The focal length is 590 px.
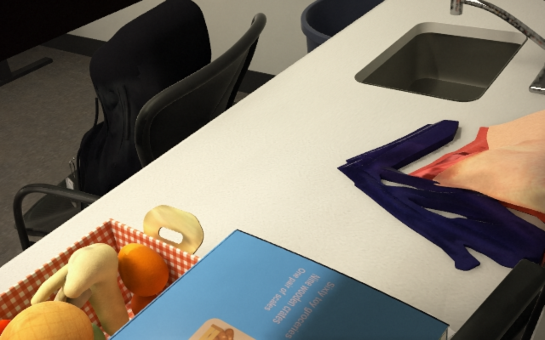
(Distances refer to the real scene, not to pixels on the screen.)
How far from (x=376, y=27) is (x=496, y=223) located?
2.454ft

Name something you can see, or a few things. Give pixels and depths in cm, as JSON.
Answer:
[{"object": "dark blue cloth", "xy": [490, 223], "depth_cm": 75.3}, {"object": "orange toy food", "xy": [152, 269], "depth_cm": 60.7}, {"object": "pale yellow toy food", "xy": [88, 272], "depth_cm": 55.2}]

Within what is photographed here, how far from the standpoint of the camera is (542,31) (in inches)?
49.74

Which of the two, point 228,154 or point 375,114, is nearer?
point 228,154

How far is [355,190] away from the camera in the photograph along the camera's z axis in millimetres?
849

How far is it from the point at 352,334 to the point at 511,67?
87.2cm

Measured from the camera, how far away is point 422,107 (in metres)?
1.036

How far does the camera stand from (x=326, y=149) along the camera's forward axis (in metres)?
0.951

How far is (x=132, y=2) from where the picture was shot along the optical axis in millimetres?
33

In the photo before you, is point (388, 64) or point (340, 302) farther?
point (388, 64)

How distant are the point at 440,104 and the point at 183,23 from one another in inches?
21.58

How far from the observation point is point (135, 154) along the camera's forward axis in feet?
4.016

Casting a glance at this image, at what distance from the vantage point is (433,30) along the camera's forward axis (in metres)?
1.385

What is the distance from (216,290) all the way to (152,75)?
789 millimetres

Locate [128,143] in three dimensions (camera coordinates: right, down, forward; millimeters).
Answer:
(-297, -55, 1213)

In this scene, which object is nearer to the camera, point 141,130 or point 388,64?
point 141,130

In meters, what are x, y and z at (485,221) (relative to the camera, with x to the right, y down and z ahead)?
(0.274, 0.066, 0.758)

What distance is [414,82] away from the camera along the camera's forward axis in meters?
1.440
